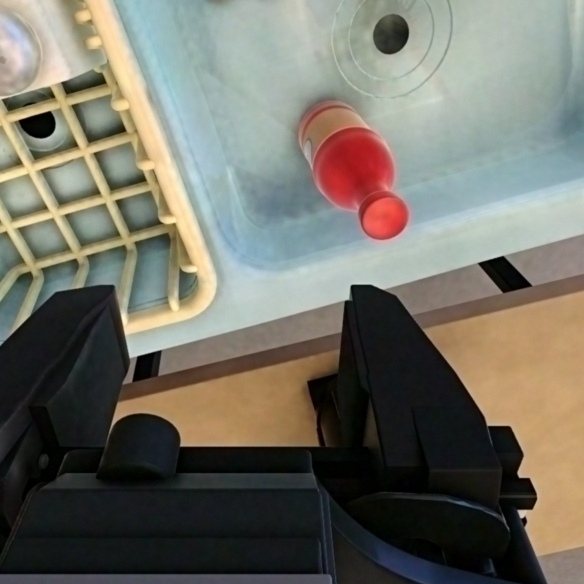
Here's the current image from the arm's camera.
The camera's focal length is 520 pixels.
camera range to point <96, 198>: 0.267 m
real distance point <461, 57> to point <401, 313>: 0.204 m
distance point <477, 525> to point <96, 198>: 0.244 m
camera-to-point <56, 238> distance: 0.284 m
